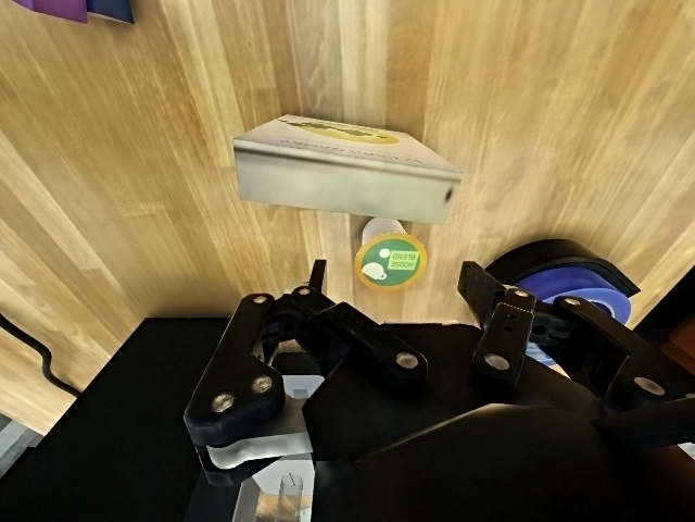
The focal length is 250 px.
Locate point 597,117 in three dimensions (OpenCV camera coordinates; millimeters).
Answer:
(168, -96, 165)

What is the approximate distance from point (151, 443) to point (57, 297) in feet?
0.650

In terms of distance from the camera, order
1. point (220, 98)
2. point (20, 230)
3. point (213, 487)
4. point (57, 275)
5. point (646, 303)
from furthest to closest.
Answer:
point (646, 303), point (57, 275), point (20, 230), point (213, 487), point (220, 98)

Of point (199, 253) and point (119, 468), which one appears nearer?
point (119, 468)

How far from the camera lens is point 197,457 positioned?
0.547 ft

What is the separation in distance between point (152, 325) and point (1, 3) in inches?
9.47

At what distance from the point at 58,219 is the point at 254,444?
0.266m

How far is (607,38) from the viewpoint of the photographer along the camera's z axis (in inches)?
5.58

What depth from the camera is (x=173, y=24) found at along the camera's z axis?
13.5 cm

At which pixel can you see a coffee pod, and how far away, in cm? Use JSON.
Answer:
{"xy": [392, 265], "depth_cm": 17.7}

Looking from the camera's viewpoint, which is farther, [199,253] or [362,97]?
[199,253]

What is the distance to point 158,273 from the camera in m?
0.235

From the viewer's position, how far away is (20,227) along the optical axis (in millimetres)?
205

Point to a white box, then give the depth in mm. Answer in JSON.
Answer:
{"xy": [362, 161], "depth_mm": 86}

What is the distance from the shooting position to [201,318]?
266 millimetres

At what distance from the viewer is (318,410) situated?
0.210ft

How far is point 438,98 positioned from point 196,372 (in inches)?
11.19

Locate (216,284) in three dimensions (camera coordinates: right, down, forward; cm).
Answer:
(-13.0, 2.3, 24.4)

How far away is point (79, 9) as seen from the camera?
0.361 ft
